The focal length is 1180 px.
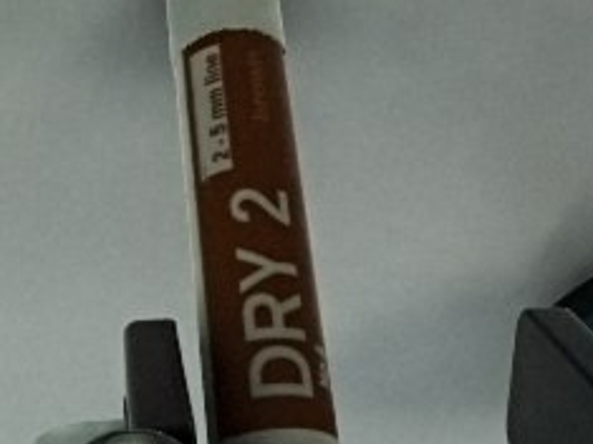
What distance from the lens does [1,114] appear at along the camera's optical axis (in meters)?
0.215

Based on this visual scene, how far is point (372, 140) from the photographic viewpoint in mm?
239

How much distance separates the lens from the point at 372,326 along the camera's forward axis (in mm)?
313

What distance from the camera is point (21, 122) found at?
0.714 ft

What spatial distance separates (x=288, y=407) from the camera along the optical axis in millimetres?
147

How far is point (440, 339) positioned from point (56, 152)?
137 millimetres

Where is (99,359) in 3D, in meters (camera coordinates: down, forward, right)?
(0.037, 0.310, -0.052)

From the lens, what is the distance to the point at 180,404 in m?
0.134

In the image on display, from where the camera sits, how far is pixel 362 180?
25.1cm

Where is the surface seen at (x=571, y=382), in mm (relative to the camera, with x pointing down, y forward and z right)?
(20, 152, 34)

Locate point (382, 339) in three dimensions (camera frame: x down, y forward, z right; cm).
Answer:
(3.1, 32.0, 2.2)

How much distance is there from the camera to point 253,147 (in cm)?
16.7

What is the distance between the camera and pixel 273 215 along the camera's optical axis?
162mm
